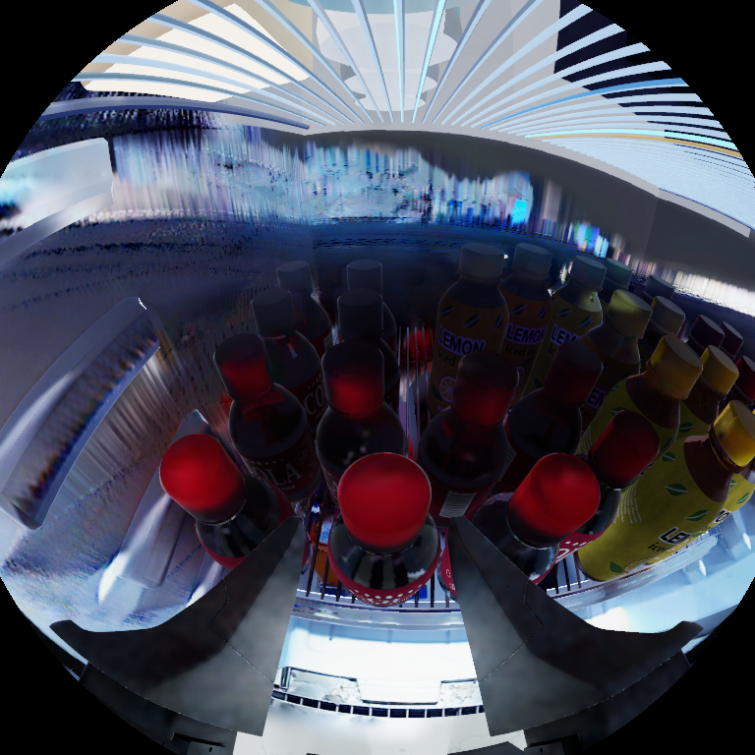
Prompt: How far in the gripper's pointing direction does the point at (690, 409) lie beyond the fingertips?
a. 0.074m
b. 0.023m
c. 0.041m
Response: b.

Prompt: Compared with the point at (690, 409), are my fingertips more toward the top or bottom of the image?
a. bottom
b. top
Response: a.

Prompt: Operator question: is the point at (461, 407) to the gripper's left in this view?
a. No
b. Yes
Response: a.

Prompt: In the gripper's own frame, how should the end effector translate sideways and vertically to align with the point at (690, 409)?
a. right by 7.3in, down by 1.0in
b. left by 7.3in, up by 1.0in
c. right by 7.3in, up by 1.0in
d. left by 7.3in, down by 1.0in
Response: c.

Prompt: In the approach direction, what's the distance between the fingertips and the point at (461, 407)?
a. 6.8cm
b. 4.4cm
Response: b.

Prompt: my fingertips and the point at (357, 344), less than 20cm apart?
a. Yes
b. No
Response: a.

